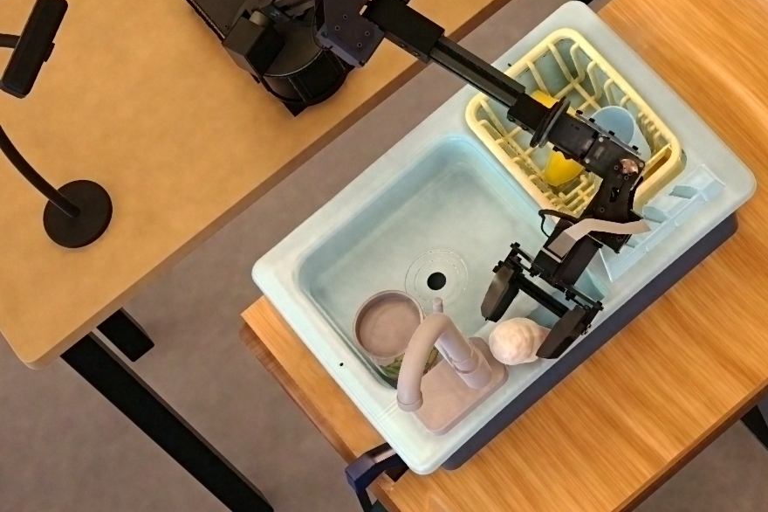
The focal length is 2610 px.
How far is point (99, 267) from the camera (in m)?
2.558
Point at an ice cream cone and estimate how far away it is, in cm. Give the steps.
Location: (517, 341)
Edges: (505, 364), (527, 318)
Span in pixels = √((527 − 505)² + (364 − 318)²) = 51 px
True span ≈ 4.5 cm
Distance = focal length × true span ÷ span in pixels = 2610 × 4.5 ÷ 51 = 230.3 cm
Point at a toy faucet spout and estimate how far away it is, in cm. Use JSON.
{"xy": [406, 392], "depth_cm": 212.0}
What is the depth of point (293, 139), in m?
2.560
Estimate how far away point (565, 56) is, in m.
2.415
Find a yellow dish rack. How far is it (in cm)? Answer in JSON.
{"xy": [668, 157], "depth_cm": 233.8}
